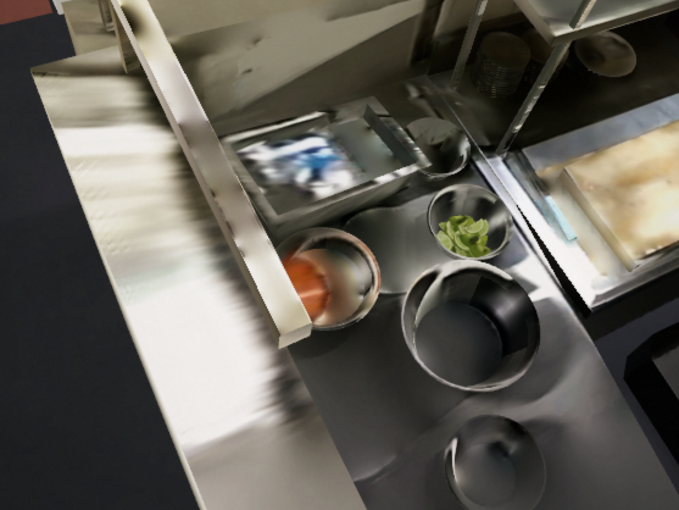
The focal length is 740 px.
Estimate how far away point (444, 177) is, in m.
1.77
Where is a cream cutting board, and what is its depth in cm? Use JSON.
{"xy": [662, 184], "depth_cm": 185.8}
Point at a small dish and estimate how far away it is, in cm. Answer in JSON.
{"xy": [613, 53], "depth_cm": 213.5}
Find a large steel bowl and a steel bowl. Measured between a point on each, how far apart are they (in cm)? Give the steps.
Large steel bowl: at (499, 331), depth ≈ 162.1 cm
Steel bowl: at (511, 456), depth ≈ 147.8 cm
Offset across the image ≈ 22.9 cm
Depth offset = 162.1 - 147.8 = 14.3 cm
Total distance = √(offset across the image² + depth offset²) = √(22.9² + 14.3²) = 27.0 cm
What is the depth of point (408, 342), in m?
1.46
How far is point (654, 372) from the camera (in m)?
2.40
